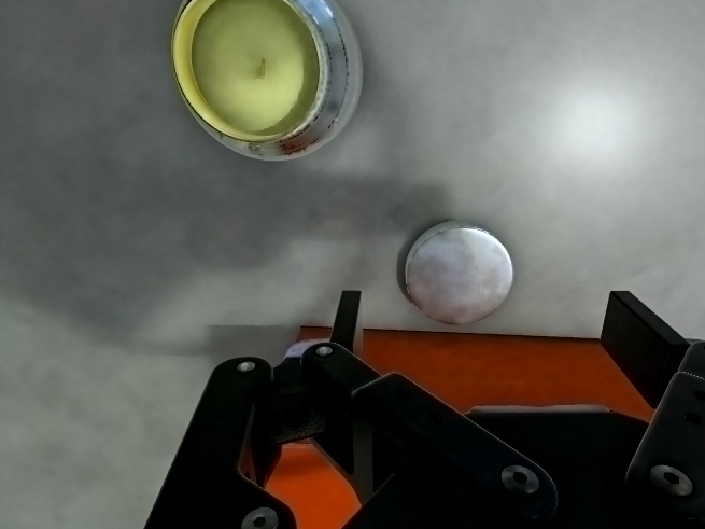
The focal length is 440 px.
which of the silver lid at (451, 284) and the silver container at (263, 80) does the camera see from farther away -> the silver lid
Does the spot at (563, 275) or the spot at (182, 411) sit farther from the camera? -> the spot at (182, 411)
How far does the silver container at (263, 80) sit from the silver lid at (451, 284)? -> 146 millimeters
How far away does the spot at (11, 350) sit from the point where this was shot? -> 319 millimeters
